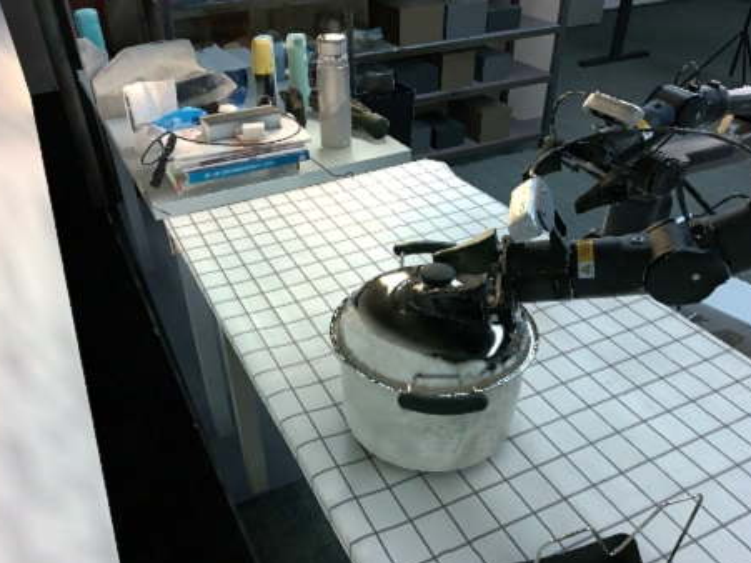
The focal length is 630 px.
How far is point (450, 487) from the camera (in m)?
0.67
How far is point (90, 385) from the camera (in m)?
1.96
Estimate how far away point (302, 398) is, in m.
0.78
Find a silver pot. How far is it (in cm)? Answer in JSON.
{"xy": [383, 422], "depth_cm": 65.6}
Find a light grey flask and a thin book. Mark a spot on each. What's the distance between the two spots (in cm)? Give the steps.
Light grey flask: at (333, 79), depth ≈ 136.6 cm
Thin book: at (238, 155), depth ≈ 128.7 cm
Difference across the image ≈ 27.0 cm
Depth difference = 136.6 - 128.7 = 7.9 cm
Total distance = √(difference across the image² + depth difference²) = √(27.0² + 7.9²) = 28.1 cm
